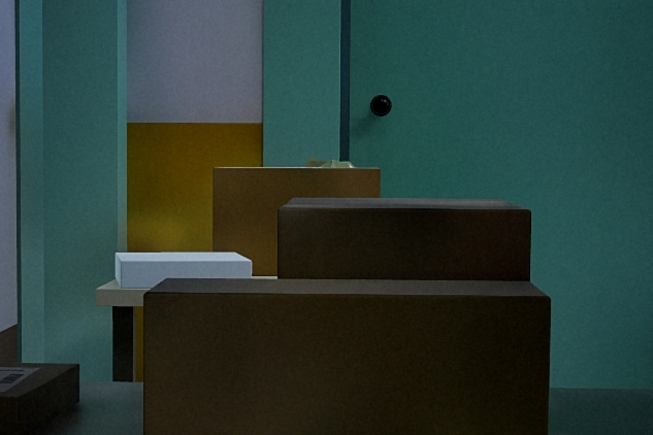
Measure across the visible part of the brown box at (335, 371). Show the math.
Actual span ≈ 25.9 cm
Edges: (143, 370), (549, 374)
Span in the image = √((549 - 143)² + (374 - 370)²) = 406 px
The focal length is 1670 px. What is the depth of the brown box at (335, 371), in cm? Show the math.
Depth = focal length × actual span / span in the image = 1670 × 25.9 / 406 = 106.5 cm
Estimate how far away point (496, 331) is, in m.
1.058
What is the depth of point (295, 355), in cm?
106.7
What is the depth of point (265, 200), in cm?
265.4
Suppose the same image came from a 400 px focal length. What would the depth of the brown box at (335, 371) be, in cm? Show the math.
Depth = focal length × actual span / span in the image = 400 × 25.9 / 406 = 25.5 cm
